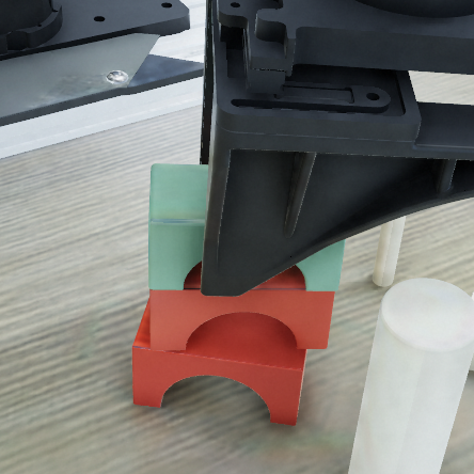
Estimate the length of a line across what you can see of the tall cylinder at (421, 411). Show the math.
Real size ~ 2.8 cm
Endpoints: (363, 397), (454, 419)
Apparent size = sqrt((454 - 363)**2 + (419 - 397)**2) = 94 px
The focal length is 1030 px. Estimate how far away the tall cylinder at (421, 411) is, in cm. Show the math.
Distance from the camera = focal length * real size / apparent size = 1030 * 2.8 / 94 = 30.7 cm
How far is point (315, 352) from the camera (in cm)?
39.5
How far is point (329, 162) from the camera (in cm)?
27.9
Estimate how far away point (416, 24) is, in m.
0.253
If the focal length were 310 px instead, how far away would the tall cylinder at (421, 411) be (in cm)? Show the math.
Distance from the camera = focal length * real size / apparent size = 310 * 2.8 / 94 = 9.2 cm
